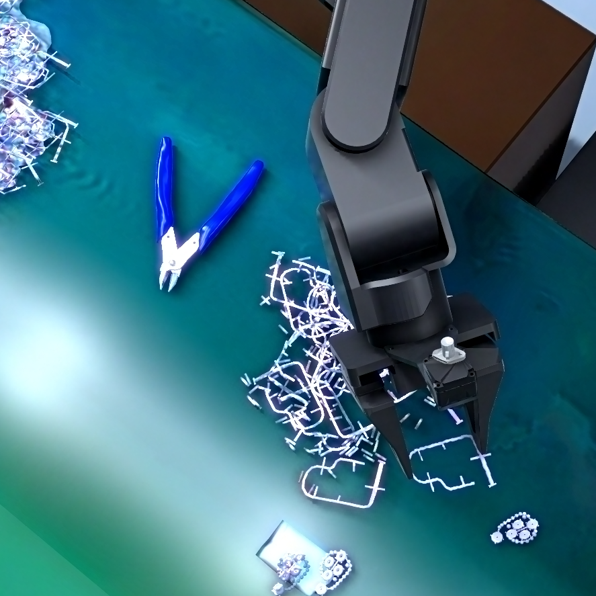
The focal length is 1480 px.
camera range to the point at (x=252, y=285): 112 cm
camera range to the point at (x=234, y=394): 109 cm
camera range to the point at (x=214, y=300): 112 cm
camera range to the point at (x=494, y=486): 106 cm
camera range to the point at (x=537, y=55): 164 cm
camera range to the point at (x=118, y=99): 118 cm
d(the point at (x=494, y=486), the point at (x=118, y=99)): 43 cm
depth at the point at (x=213, y=302): 112 cm
